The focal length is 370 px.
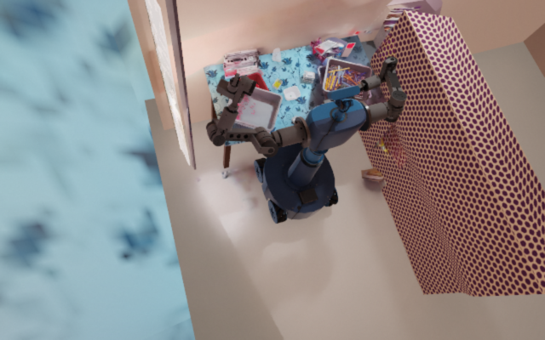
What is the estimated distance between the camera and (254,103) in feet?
7.532

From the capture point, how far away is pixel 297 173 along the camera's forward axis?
2.558 meters

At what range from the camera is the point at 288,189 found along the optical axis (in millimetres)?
2709

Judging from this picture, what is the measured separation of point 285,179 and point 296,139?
84.7 cm

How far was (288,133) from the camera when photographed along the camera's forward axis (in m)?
1.887

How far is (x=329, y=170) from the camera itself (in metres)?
2.812

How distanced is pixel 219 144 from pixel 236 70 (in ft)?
2.553

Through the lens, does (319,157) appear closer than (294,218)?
Yes

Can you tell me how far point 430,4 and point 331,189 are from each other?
140.6 cm

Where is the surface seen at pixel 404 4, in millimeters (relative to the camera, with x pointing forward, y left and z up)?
(2420, -859, 1074)

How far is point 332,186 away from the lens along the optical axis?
2769mm

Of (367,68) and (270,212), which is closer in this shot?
(367,68)

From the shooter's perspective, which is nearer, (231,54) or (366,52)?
(231,54)

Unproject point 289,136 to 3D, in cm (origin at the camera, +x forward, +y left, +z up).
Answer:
(188.5, -8.4, 17.0)

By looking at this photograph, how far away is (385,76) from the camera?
7.104 ft

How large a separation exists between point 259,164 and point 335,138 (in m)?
0.986

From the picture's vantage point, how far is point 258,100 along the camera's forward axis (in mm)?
2308
